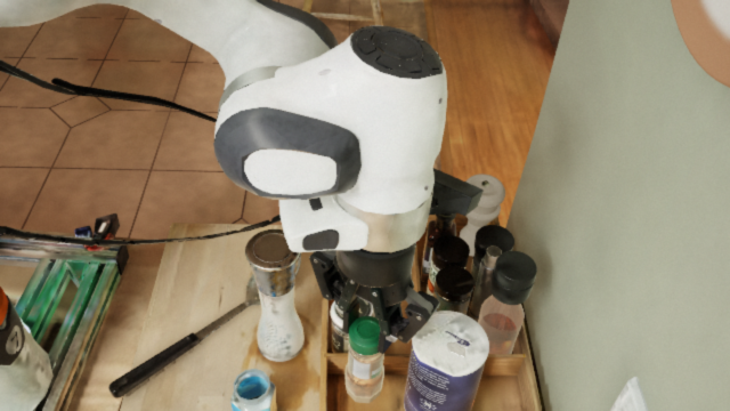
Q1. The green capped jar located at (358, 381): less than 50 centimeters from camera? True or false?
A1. false

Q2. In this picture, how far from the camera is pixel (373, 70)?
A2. Estimated at 47.0 centimeters.

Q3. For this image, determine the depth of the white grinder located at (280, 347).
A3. Around 88.2 centimeters.

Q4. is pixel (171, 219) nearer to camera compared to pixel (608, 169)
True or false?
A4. false

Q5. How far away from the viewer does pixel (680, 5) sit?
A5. Roughly 44.3 centimeters.

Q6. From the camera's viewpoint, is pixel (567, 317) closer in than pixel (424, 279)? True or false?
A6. true

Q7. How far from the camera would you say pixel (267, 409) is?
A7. It's 79.6 centimeters away.

